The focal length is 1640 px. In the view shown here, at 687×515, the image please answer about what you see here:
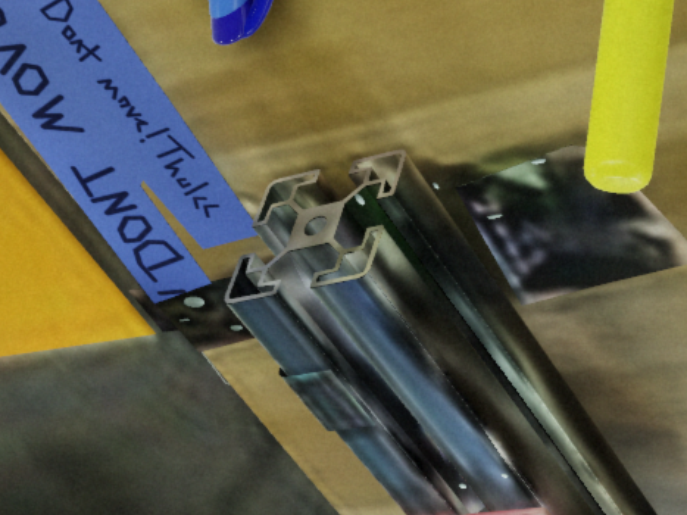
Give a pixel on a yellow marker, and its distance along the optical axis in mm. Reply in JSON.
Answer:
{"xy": [633, 61], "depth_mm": 214}

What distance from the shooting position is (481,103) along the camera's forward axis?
15.75 inches

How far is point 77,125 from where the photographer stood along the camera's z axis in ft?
1.453

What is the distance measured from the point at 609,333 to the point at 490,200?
0.189 ft

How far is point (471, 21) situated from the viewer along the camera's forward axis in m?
0.381

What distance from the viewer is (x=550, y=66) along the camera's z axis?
386 millimetres

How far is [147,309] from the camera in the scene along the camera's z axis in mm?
499

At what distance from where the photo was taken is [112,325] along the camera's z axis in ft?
6.089

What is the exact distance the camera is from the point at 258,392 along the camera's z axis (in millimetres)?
518

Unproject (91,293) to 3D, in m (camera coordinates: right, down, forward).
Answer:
(-0.279, 0.040, 1.819)

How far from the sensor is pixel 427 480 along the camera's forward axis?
45.0 centimetres

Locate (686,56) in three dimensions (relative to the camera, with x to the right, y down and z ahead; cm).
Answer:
(7.8, -4.6, 37.3)
